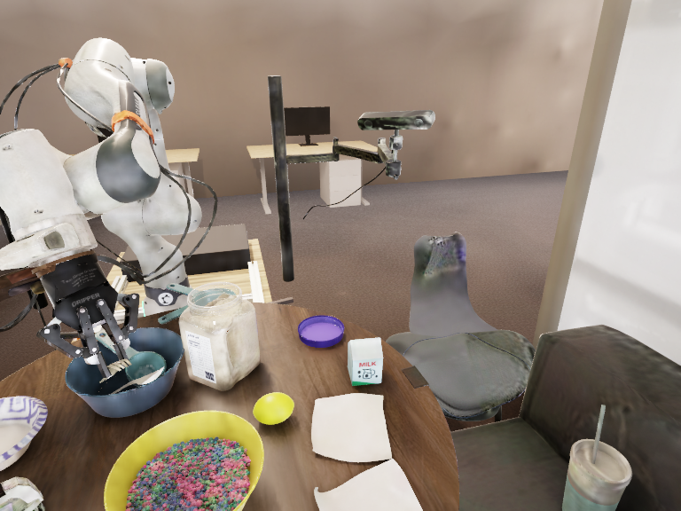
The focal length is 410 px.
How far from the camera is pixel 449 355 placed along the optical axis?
5.803ft

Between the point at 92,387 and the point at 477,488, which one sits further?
the point at 477,488

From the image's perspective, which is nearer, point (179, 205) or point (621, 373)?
point (179, 205)

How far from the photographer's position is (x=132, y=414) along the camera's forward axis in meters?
0.639

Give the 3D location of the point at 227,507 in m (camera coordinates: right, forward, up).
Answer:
(-0.129, 0.470, -0.287)

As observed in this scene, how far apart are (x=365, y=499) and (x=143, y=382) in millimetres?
349

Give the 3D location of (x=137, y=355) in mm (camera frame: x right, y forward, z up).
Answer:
(-345, 704, -170)

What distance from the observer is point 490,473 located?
1312mm

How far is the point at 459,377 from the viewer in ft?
5.441

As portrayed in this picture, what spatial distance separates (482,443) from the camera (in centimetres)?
142.0

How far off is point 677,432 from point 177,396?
115.7 centimetres

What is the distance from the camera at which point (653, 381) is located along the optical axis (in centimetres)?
116.0

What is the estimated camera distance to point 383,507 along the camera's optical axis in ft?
1.641

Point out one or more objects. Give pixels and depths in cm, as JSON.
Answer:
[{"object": "yellow bowl", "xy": [122, 483], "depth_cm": 48.3}, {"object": "tumbler", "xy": [603, 479], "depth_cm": 103.8}, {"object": "jar", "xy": [224, 318], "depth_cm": 65.8}]

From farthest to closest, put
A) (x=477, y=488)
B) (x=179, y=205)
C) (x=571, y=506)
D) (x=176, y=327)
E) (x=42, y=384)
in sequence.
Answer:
(x=477, y=488)
(x=571, y=506)
(x=179, y=205)
(x=176, y=327)
(x=42, y=384)

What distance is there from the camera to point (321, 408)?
2.107 feet

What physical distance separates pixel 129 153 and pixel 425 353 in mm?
1467

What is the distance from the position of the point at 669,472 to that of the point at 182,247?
1.689 metres
